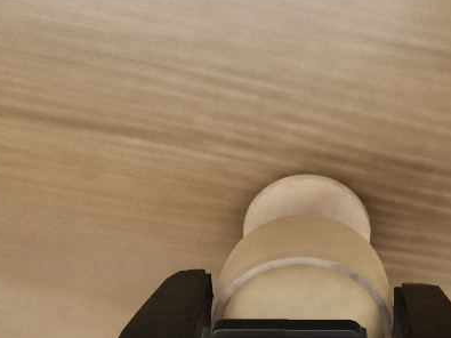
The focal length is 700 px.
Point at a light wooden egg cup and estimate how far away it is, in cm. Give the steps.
Location: (343, 231)
Opposite edges: (237, 243), (388, 282)
Size in pixels = sqrt((388 - 237)^2 + (282 - 243)^2) = 156 px
True size: about 4.1 cm
Depth = focal length * true size / size in pixels = 700 * 4.1 / 156 = 18.4 cm
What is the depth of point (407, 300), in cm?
17.6
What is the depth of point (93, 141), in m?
0.22
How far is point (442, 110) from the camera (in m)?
0.22
